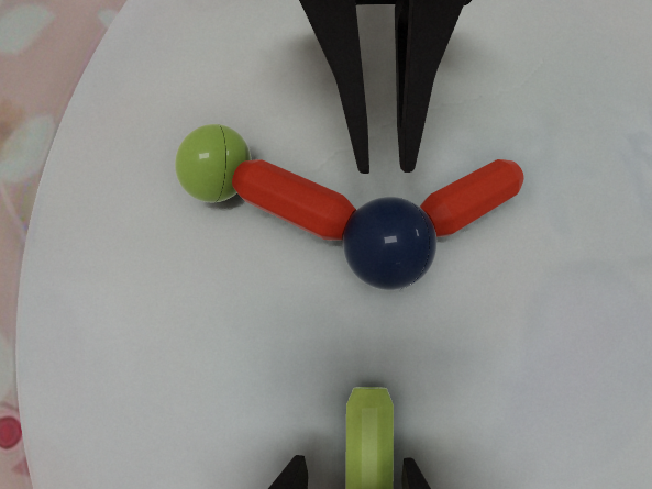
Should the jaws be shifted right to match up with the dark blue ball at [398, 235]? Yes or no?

Yes.

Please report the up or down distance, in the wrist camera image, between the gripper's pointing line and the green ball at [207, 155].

10.6 cm up.

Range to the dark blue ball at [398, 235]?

10.7 cm.

